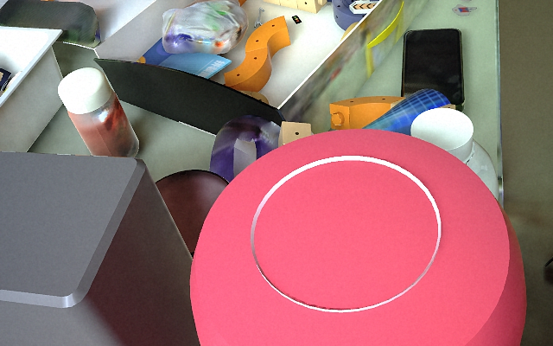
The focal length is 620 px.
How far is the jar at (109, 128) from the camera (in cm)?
79.7
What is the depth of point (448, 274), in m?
0.291
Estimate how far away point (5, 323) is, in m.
0.342
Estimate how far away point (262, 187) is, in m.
0.349
